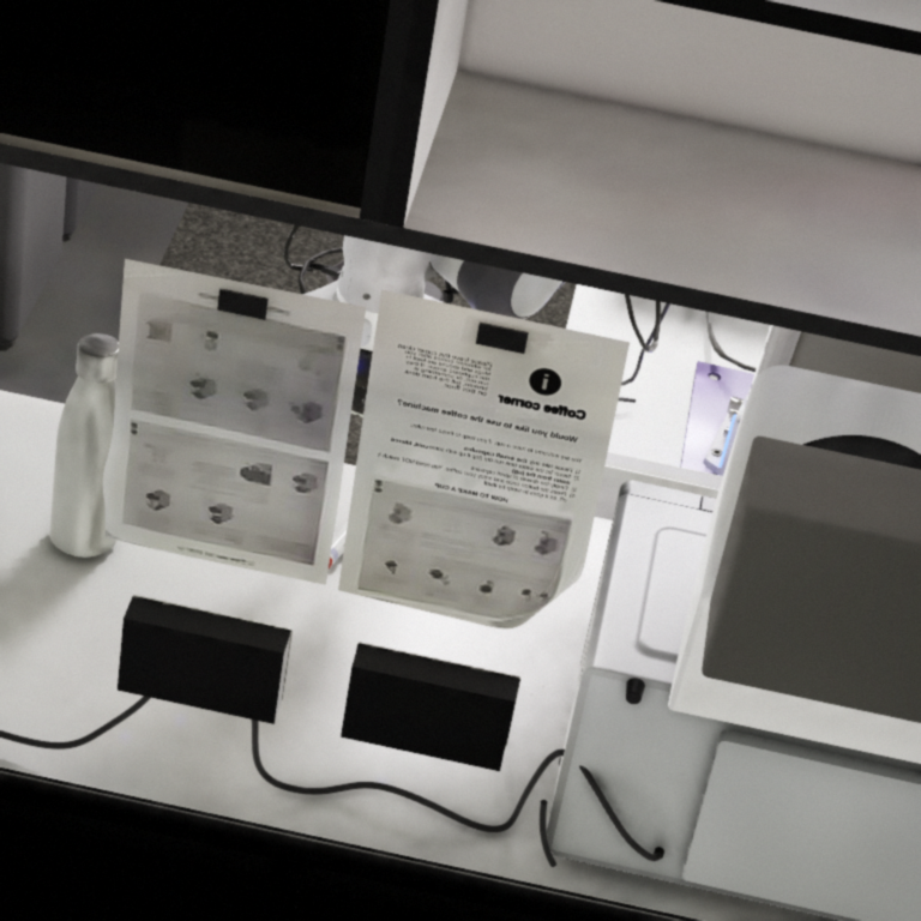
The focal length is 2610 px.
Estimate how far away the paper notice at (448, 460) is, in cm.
217.1
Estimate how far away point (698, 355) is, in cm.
350.4
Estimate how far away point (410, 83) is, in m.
1.963
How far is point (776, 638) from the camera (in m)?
2.226
